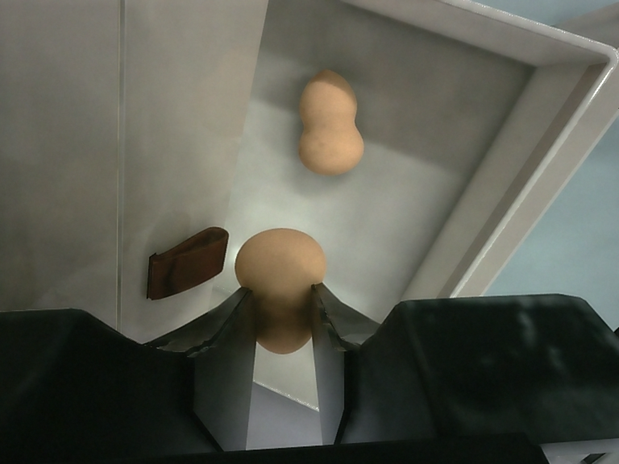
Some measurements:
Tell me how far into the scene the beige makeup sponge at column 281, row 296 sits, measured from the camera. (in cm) About 12.4 cm.
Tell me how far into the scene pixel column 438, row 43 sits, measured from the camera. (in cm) About 17.4 cm.
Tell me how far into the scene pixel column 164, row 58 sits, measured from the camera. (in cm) About 8.5 cm.
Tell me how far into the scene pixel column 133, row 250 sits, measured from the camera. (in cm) About 10.5 cm.
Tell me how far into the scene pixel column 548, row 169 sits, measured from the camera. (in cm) About 12.8 cm.
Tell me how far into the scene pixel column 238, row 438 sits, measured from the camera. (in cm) About 9.5 cm.
